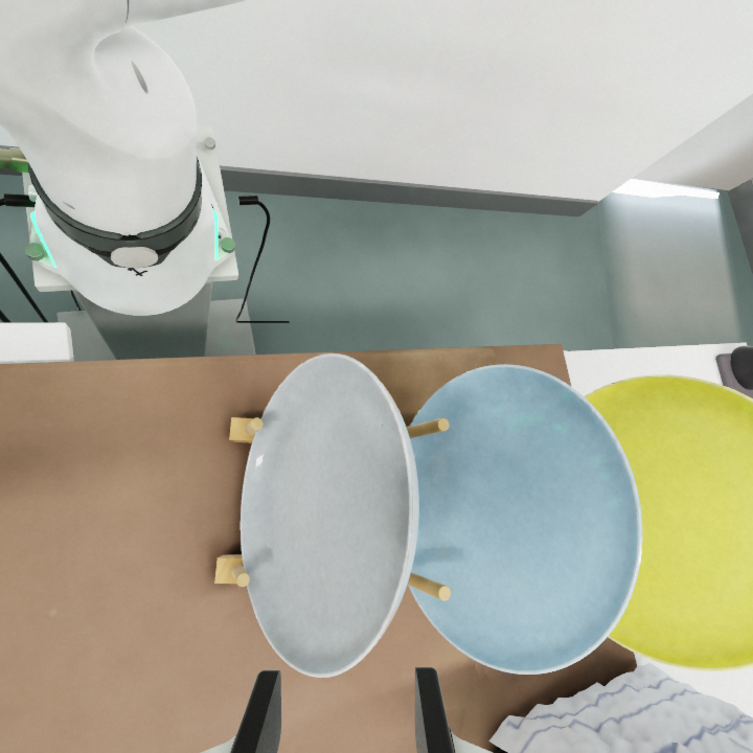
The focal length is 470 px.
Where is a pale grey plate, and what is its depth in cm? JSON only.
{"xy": [333, 596], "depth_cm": 27.5}
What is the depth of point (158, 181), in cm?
31.0
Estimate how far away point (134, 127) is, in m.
0.266
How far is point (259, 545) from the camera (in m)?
0.345
